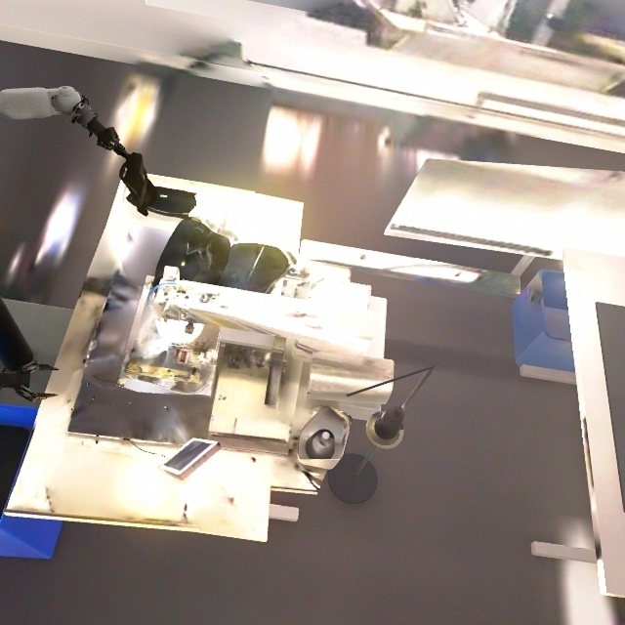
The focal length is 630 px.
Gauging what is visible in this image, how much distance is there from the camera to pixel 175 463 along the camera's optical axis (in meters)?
1.966

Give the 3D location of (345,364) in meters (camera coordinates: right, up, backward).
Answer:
(0.119, -0.190, -2.286)

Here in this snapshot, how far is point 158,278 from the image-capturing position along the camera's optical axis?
2.451m

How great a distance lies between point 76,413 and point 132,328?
37.0 centimetres

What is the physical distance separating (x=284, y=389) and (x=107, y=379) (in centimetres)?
63.5

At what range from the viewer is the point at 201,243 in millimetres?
2509

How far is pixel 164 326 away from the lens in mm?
2376

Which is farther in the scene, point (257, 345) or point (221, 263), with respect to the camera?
point (221, 263)

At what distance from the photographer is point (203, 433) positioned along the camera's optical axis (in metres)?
2.202

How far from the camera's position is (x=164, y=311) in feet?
6.949

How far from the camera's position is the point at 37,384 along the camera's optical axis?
2725 millimetres

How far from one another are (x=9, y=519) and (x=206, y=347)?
0.864 metres

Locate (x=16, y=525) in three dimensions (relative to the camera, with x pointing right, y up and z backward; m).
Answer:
(-1.011, -0.728, -2.144)

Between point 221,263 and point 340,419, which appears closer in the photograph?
point 340,419

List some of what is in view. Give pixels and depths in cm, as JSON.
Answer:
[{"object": "white control panel", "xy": [206, 449], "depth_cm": 192.0}, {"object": "white sewing machine", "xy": [317, 325], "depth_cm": 216.4}, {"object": "black zippered bag", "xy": [133, 165], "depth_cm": 244.4}]

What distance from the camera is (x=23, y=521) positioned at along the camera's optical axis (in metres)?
2.217

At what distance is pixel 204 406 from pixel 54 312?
1.088 metres

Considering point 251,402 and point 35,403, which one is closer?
point 251,402
